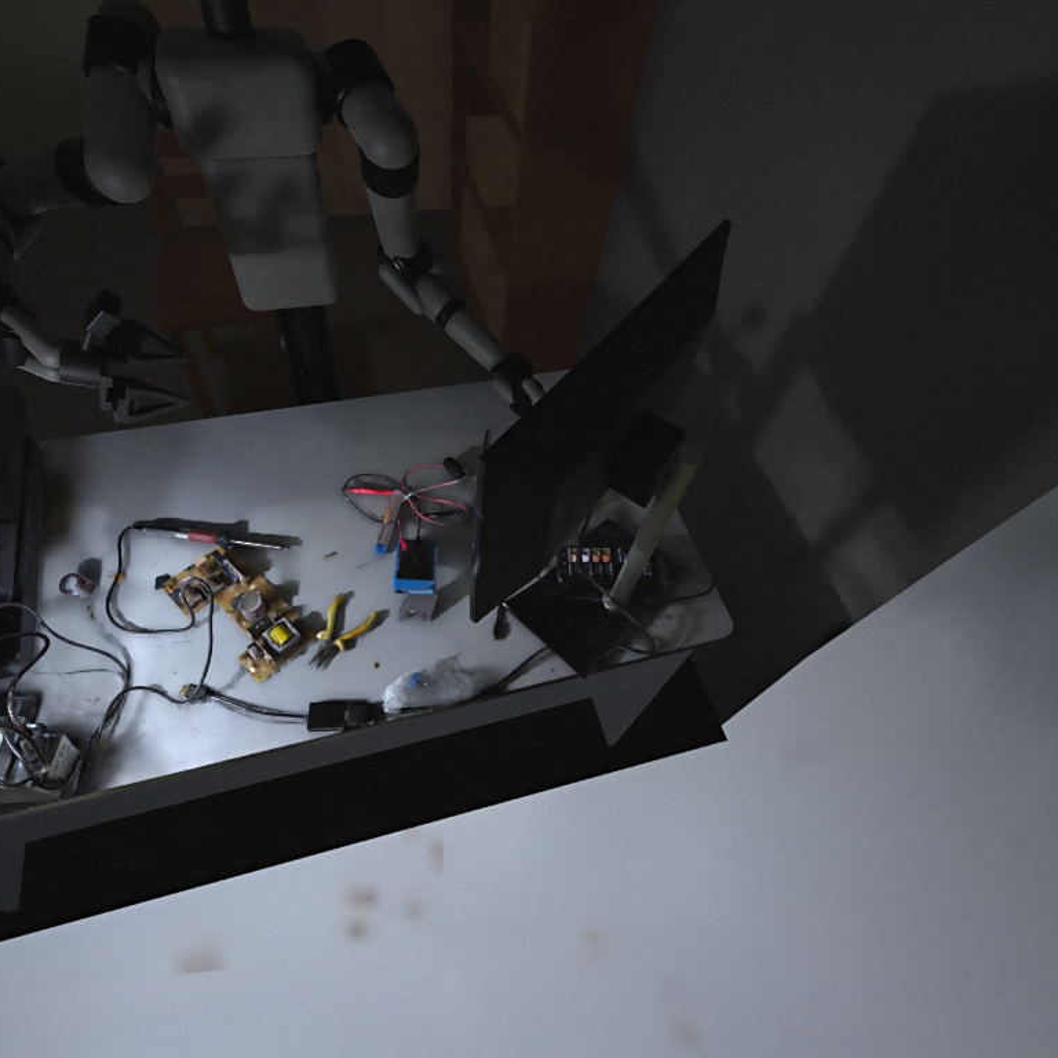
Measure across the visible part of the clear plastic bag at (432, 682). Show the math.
Actual span ≈ 12.2 cm
Opposite edges: (381, 696), (461, 675)
Span in the image = sqrt((461 - 381)^2 + (696 - 675)^2) = 83 px
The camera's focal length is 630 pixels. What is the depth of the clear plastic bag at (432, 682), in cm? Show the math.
Distance = focal length * actual span / span in the image = 630 * 12.2 / 83 = 92.6 cm
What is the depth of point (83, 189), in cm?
86.2
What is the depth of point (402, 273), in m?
1.138
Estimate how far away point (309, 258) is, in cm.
108.6
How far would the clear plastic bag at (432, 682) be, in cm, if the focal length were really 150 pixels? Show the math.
Distance = focal length * actual span / span in the image = 150 * 12.2 / 83 = 22.0 cm
